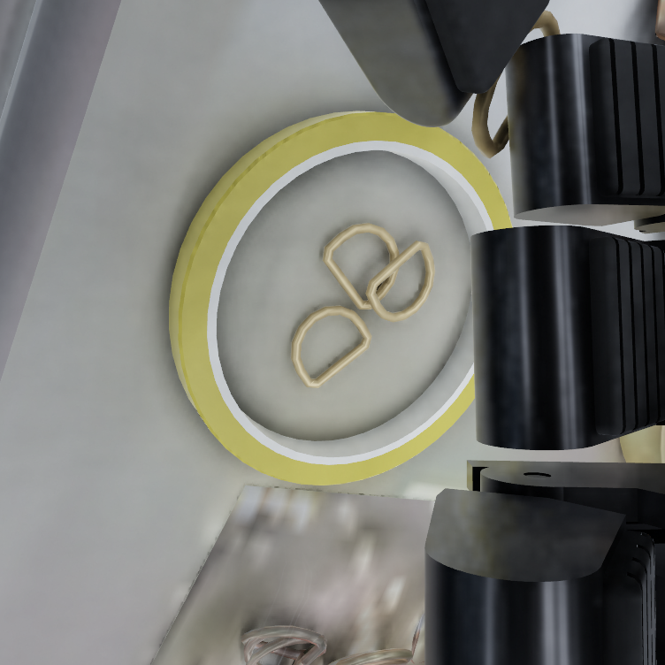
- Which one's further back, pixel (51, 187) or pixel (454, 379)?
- Pixel (454, 379)
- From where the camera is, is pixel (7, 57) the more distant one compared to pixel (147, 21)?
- Yes
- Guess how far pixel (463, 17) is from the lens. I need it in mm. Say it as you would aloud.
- Seventy millimetres
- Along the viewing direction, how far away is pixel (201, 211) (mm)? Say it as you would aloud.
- One hundred thirty-seven millimetres
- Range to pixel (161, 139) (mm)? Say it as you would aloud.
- One hundred thirty-one millimetres
